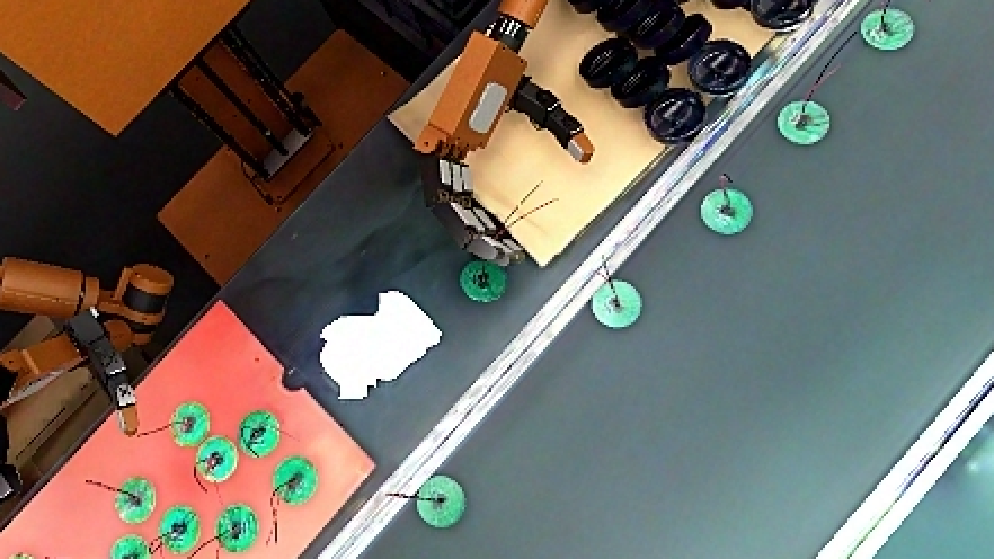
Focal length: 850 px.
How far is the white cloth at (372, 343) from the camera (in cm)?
113.6
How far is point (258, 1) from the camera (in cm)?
234.4
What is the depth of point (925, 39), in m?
1.073
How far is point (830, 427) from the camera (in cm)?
96.2
